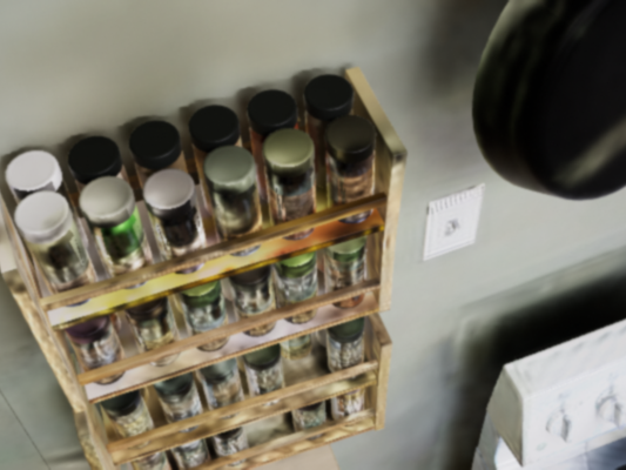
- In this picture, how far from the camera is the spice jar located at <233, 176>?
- ~71.5 centimeters.
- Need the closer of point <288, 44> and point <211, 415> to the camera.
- Point <288, 44>.
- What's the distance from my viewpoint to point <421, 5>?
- ~78.2 centimeters.
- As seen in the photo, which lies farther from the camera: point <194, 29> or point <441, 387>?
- Point <441, 387>.
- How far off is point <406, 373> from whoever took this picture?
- ~134.4 centimeters.
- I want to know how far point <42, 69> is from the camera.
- ~68.7 centimeters.
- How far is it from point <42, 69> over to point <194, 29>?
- ~11.6 centimeters.
